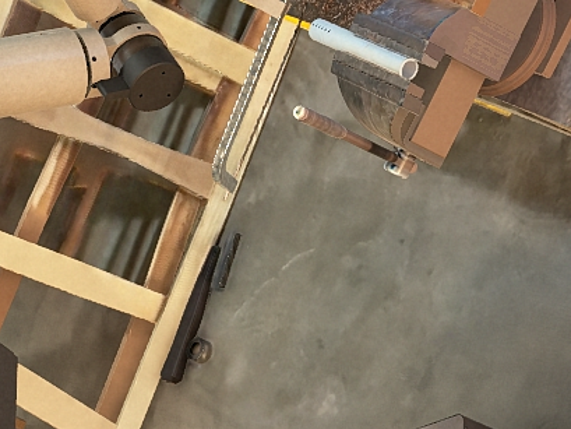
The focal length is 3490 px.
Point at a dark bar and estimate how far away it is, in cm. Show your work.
Position in the image: (187, 322)
Opposite edges: (169, 382), (213, 246)
Size in pixels = sqrt((213 - 169)^2 + (382 - 246)^2) = 143 px
Physical size: about 23.4 cm
Depth = focal length * physical size / size in pixels = 3490 * 23.4 / 143 = 571.1 cm
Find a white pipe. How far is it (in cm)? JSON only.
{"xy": [325, 31], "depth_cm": 412.3}
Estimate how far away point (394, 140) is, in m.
4.06
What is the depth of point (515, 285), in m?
5.13
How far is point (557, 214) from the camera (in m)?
5.11
